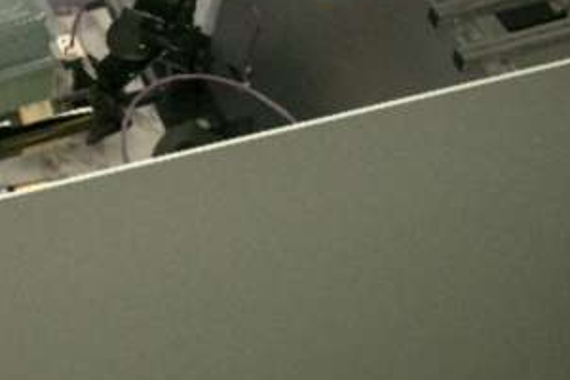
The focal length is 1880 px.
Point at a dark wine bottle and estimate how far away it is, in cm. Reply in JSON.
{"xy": [46, 120], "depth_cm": 293.3}
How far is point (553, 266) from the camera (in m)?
2.138
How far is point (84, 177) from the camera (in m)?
1.748
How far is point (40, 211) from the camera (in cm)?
176.2
